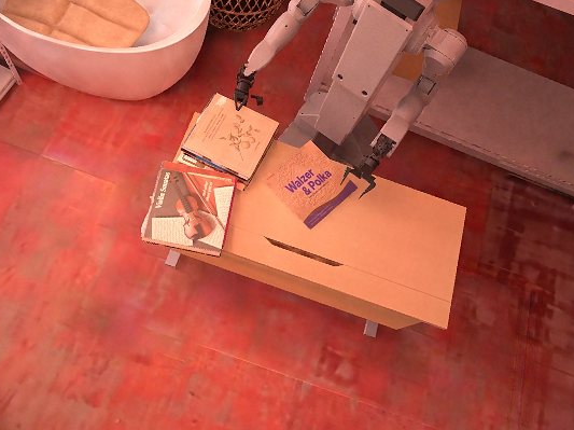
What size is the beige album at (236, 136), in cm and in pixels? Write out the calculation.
Real size ~ 31.2 cm
Opposite edges: (200, 119), (263, 150)
Apparent size = sqrt((263 - 200)**2 + (150 - 119)**2) = 70 px
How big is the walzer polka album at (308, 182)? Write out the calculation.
Real size ~ 30.9 cm
Opposite edges: (286, 159), (334, 208)
Apparent size = sqrt((334 - 286)**2 + (208 - 159)**2) = 69 px
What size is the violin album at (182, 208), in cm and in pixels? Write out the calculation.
Real size ~ 31.6 cm
Opposite edges: (150, 202), (227, 217)
Apparent size = sqrt((227 - 150)**2 + (217 - 202)**2) = 78 px
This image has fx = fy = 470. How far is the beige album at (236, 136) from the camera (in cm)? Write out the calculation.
Depth = focal length * real size / apparent size = 470 * 31.2 / 70 = 209.5 cm
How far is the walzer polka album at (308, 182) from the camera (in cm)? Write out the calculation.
Depth = focal length * real size / apparent size = 470 * 30.9 / 69 = 210.5 cm
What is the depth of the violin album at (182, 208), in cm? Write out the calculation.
Depth = focal length * real size / apparent size = 470 * 31.6 / 78 = 190.4 cm
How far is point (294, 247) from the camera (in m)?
2.000
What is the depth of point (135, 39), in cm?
294.4
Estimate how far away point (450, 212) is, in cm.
215.1
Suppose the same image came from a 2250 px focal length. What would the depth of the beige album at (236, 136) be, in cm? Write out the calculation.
Depth = focal length * real size / apparent size = 2250 * 31.2 / 70 = 1002.9 cm
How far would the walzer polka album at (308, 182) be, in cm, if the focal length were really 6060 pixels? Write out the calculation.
Depth = focal length * real size / apparent size = 6060 * 30.9 / 69 = 2713.8 cm
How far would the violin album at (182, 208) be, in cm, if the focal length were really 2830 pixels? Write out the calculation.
Depth = focal length * real size / apparent size = 2830 * 31.6 / 78 = 1146.5 cm
